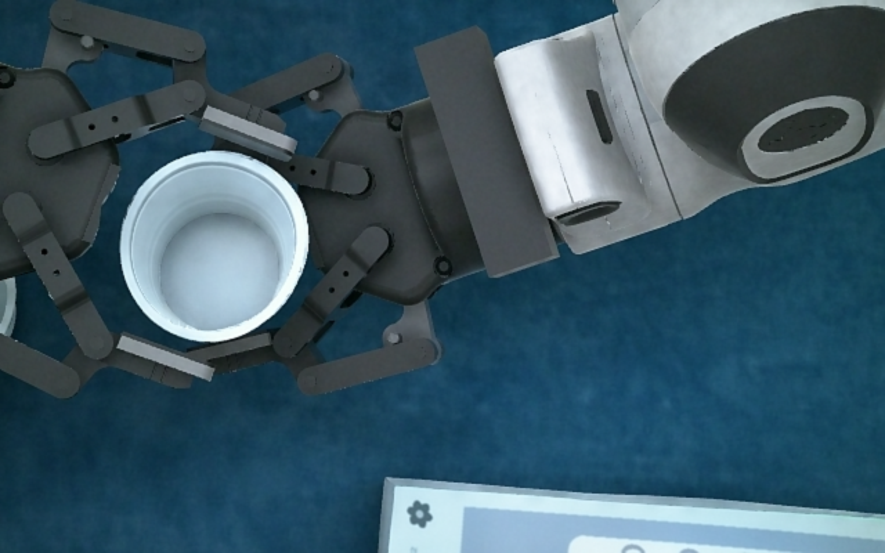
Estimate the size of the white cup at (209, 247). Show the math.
Physical size ≈ 7.4 cm
Endpoints: (168, 331), (253, 161)
Size in the image = √((253 − 168)² + (331 − 161)²) = 190 px
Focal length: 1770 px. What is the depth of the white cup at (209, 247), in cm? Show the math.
Depth = focal length × physical size / size in the image = 1770 × 7.4 / 190 = 68.9 cm
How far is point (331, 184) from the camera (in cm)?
72.3
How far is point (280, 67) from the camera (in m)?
0.859
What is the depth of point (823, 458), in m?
0.867
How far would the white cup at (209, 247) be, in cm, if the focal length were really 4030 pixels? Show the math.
Depth = focal length × physical size / size in the image = 4030 × 7.4 / 190 = 157.0 cm
